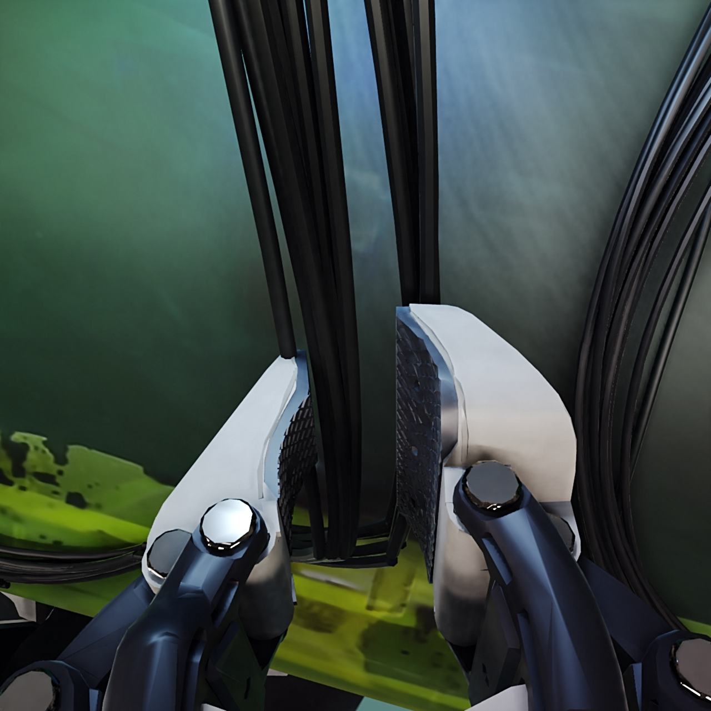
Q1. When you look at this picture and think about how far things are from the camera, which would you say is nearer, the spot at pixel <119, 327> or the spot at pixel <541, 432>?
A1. the spot at pixel <541, 432>

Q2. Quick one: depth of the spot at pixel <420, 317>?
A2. approximately 9.8 cm

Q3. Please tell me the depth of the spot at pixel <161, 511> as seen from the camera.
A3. approximately 9.6 cm

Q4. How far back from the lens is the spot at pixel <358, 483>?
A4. approximately 13.9 cm

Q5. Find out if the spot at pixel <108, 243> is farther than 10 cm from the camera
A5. yes

